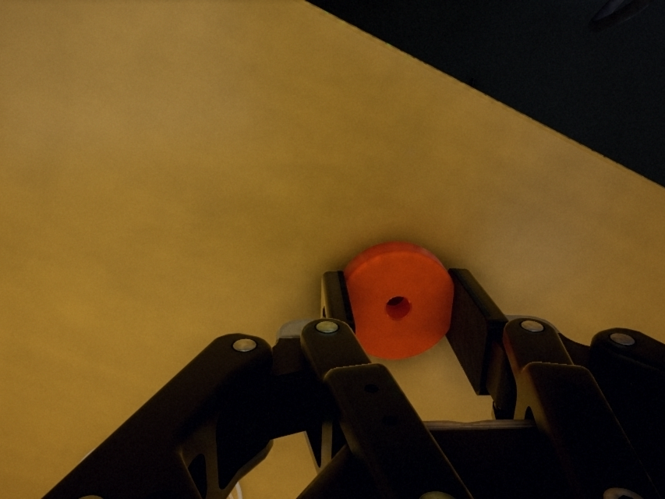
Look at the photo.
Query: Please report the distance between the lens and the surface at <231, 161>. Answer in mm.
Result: 156 millimeters
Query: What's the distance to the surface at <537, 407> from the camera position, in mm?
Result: 97 millimeters
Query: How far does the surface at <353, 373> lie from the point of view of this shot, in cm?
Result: 10.0 centimeters
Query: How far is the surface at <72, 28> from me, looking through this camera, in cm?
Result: 14.2 centimeters
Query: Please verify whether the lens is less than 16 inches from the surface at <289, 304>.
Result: yep
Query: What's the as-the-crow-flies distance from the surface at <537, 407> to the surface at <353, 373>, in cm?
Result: 3.3 centimeters
